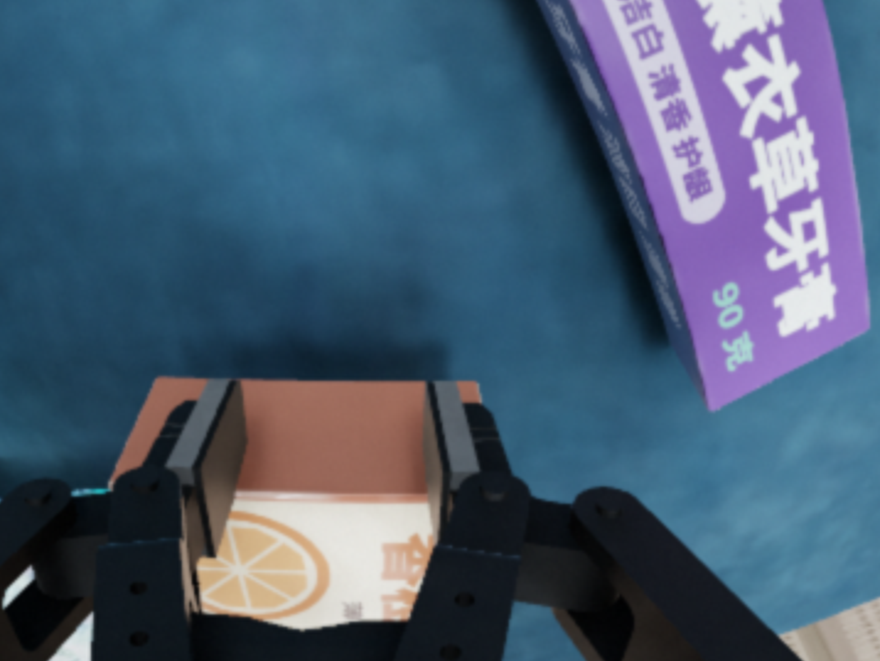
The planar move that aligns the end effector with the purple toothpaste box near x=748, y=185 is 9.3 cm to the right and 5.5 cm up.
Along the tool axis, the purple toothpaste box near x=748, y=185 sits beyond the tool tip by 0.6 cm.
